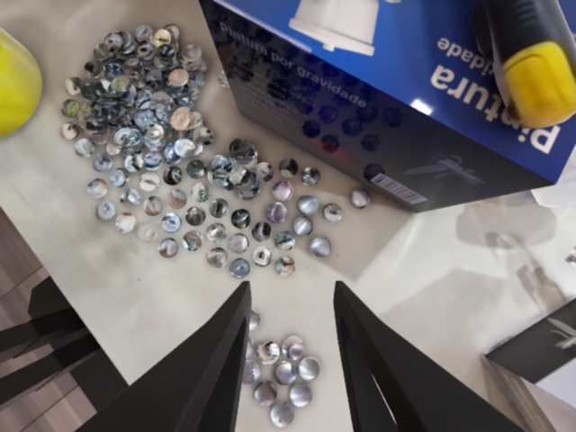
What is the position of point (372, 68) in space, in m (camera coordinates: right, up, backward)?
(0.044, 0.077, -0.126)

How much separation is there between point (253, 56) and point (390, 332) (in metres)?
0.17

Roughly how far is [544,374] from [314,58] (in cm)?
28.9

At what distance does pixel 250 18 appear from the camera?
128mm

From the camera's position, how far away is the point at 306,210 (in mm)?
242

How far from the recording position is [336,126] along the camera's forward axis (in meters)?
0.18

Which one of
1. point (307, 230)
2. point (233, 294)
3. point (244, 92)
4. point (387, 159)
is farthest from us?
point (307, 230)

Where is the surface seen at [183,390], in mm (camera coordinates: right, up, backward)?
(-22, -37, -50)

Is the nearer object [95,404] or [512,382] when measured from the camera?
[512,382]

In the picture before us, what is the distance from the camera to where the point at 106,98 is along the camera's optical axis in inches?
10.00

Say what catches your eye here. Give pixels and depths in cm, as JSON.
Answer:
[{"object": "small silvery disc", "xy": [319, 250], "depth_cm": 23.8}]

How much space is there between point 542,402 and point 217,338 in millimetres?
278

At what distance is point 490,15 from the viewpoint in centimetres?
10.8

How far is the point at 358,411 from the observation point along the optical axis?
0.267 ft

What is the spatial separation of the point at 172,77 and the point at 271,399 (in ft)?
1.07

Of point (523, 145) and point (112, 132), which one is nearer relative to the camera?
point (523, 145)

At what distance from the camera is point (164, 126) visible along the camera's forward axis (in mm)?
246

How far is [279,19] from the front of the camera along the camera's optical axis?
12.8 cm
